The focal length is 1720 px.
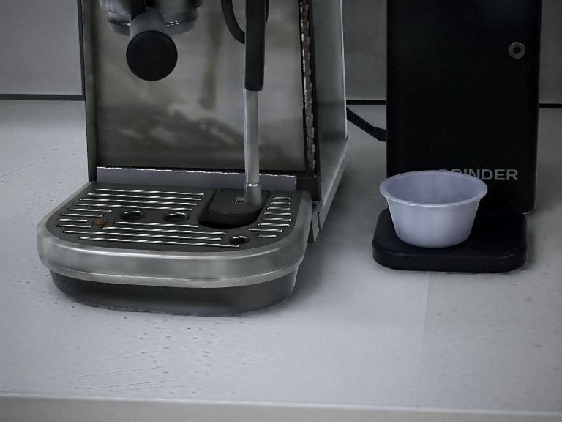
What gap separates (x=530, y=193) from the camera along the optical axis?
4.344ft

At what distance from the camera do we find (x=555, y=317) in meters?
1.15

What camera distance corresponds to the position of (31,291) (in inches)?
47.55

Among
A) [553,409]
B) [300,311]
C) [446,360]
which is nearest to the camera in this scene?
[553,409]

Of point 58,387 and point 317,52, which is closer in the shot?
point 58,387

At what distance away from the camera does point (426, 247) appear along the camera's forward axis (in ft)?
4.03

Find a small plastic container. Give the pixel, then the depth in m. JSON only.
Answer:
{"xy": [413, 195], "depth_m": 1.270}

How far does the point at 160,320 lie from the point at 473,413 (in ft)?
0.79

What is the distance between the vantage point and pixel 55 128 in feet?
5.15

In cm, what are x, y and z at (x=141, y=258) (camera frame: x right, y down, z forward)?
(-9.3, 3.1, 114.8)

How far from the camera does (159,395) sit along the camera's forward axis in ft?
3.44

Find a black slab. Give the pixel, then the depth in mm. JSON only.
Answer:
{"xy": [505, 230], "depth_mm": 1261}

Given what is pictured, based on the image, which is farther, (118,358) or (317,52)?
(317,52)

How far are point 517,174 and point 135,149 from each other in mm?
292

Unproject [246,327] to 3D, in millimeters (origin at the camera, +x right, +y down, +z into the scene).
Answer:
(-23, 77, 1142)

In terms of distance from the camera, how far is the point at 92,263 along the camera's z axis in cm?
115.8

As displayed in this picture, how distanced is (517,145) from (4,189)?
422mm

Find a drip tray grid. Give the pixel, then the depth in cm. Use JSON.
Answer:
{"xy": [138, 196], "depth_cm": 125.6}

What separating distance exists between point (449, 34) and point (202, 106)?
0.629 ft

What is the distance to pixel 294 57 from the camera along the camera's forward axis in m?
1.25
